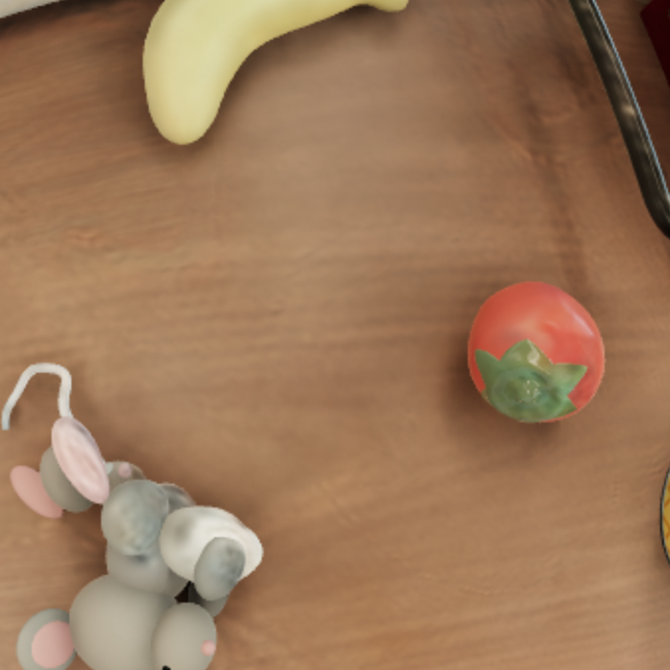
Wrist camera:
The spot at pixel (589, 409) is at a depth of 213 mm.
Between the spot at pixel (284, 38) and the red fruit at (524, 377), the one lying at greater depth is the spot at pixel (284, 38).
Looking through the camera, the spot at pixel (369, 669) is about 192 mm away.
The spot at pixel (339, 24) has a depth from the camera of 218 mm.
The camera is separated from the spot at pixel (429, 385) by 206 mm.
The distance between the camera and the spot at pixel (569, 593) comes out to 205 mm.
The spot at pixel (284, 38) and the red fruit at (524, 377) sit about 132 mm from each other.
